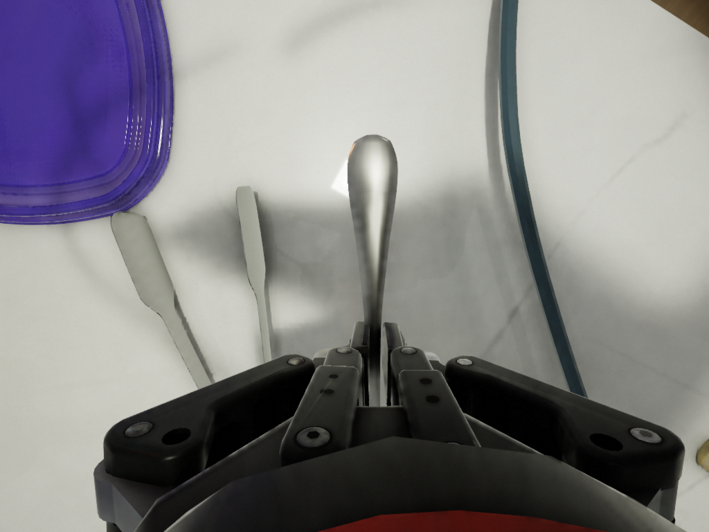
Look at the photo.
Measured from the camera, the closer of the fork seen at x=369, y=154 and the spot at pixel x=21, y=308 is the fork seen at x=369, y=154.
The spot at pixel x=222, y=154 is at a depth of 229 mm.
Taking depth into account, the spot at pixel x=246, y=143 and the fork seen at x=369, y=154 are 108 mm apart.
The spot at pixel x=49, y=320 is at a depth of 241 mm.
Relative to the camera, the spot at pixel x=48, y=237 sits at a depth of 234 mm.
